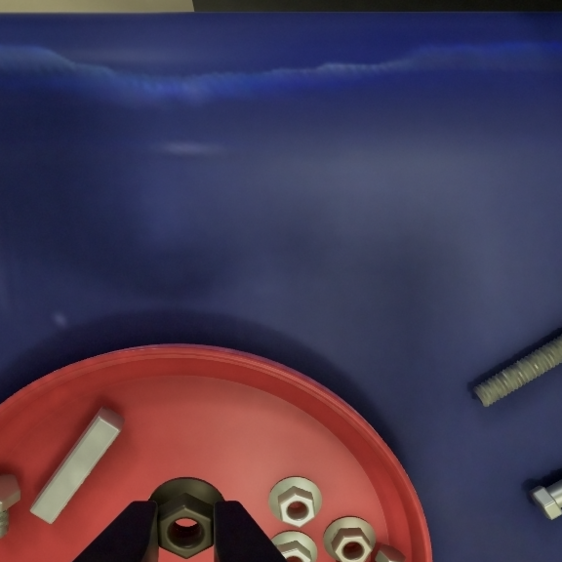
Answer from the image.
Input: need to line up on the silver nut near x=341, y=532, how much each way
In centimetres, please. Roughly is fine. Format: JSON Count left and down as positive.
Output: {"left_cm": -4, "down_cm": 4}
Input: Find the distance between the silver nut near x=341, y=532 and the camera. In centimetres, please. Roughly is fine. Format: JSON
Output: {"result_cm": 16}
